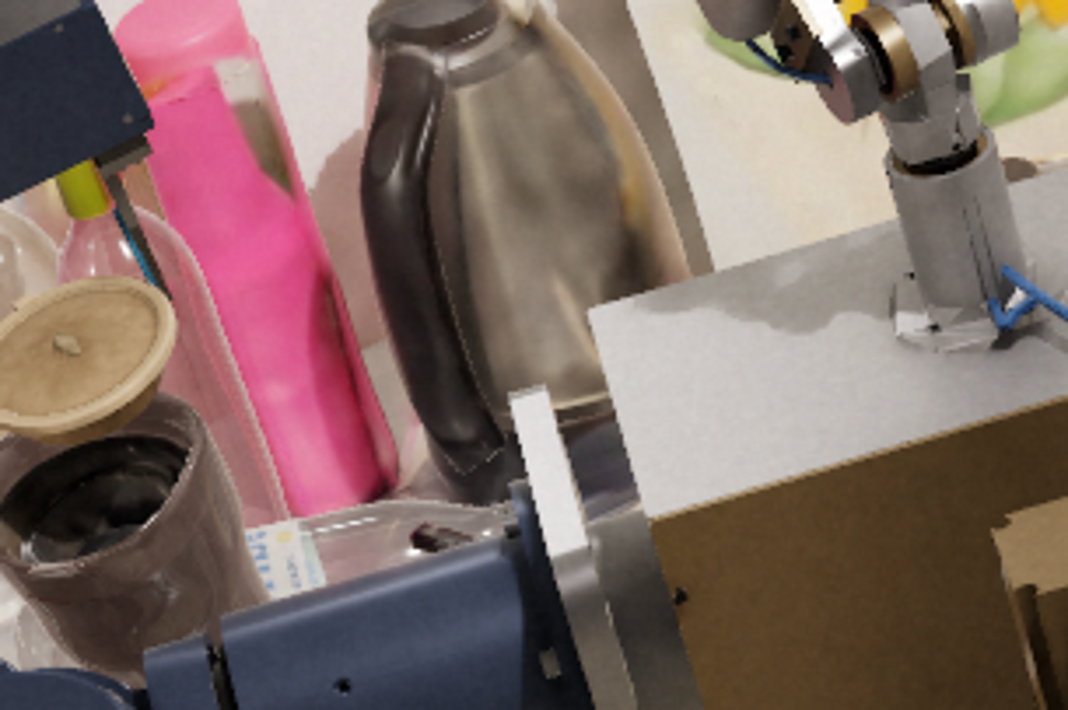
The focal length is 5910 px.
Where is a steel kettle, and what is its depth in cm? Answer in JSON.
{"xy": [530, 180], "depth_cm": 295.1}
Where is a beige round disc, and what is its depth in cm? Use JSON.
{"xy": [29, 393], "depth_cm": 264.4}
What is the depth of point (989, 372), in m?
2.221
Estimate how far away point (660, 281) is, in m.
3.001
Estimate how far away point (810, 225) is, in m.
3.151
